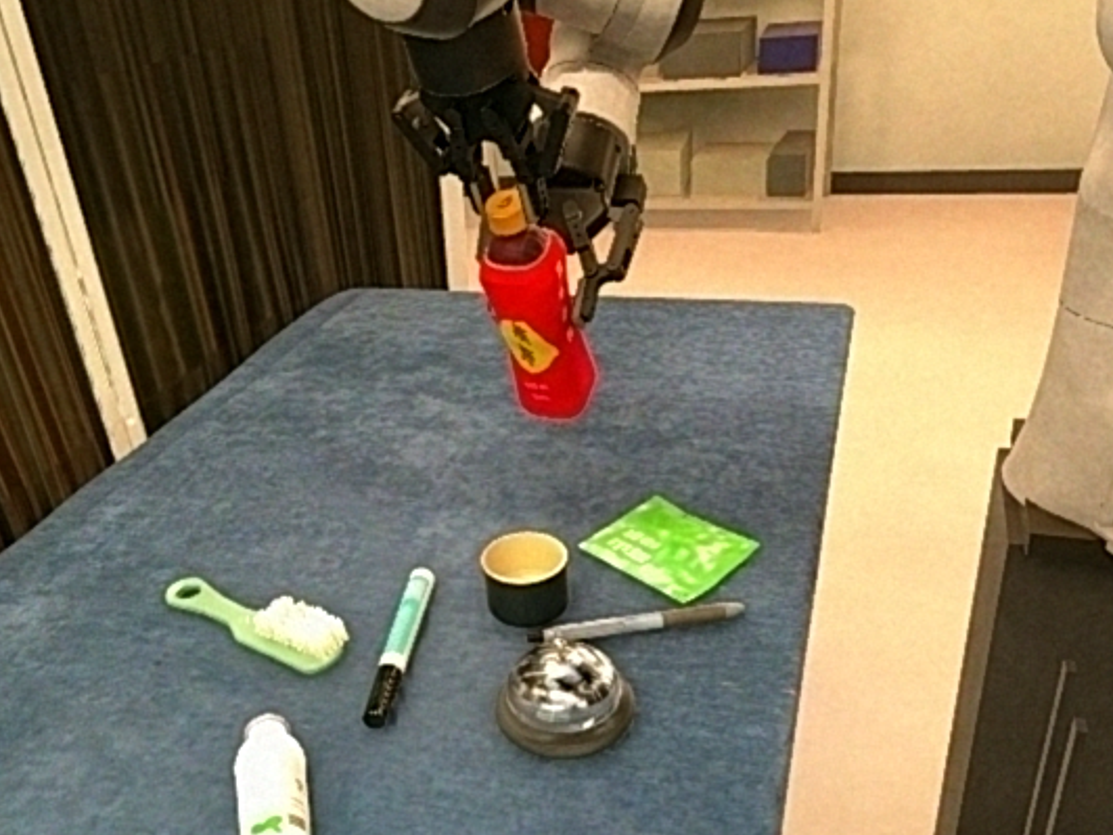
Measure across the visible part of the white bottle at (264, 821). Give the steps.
True size ≈ 3.5 cm
Edges: (240, 823), (309, 819)
Size in pixels = √((309 − 240)² + (823 − 819)²) = 69 px
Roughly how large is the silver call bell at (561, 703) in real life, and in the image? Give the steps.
True size ≈ 7.2 cm
Edges: (517, 659), (607, 748)
Size in pixels = √((607 − 517)² + (748 − 659)²) = 127 px
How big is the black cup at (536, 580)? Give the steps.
True size ≈ 5.7 cm
Edges: (483, 580), (569, 580)
Size in pixels = 569 − 483 = 86 px
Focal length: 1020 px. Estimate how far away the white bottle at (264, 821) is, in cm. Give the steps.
Distance = focal length × true size ÷ size in pixels = 1020 × 3.5 ÷ 69 = 51.7 cm
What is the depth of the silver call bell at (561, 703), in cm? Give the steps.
Distance = focal length × true size ÷ size in pixels = 1020 × 7.2 ÷ 127 = 57.8 cm
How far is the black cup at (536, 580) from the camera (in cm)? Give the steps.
Distance = focal length × true size ÷ size in pixels = 1020 × 5.7 ÷ 86 = 67.6 cm
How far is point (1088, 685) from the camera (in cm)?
73.8
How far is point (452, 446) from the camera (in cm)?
91.6
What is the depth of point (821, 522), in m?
0.75
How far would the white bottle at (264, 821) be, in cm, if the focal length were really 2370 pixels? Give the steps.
Distance = focal length × true size ÷ size in pixels = 2370 × 3.5 ÷ 69 = 120.2 cm
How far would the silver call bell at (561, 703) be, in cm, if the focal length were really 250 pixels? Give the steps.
Distance = focal length × true size ÷ size in pixels = 250 × 7.2 ÷ 127 = 14.2 cm
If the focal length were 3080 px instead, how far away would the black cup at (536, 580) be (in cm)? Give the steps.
Distance = focal length × true size ÷ size in pixels = 3080 × 5.7 ÷ 86 = 204.1 cm
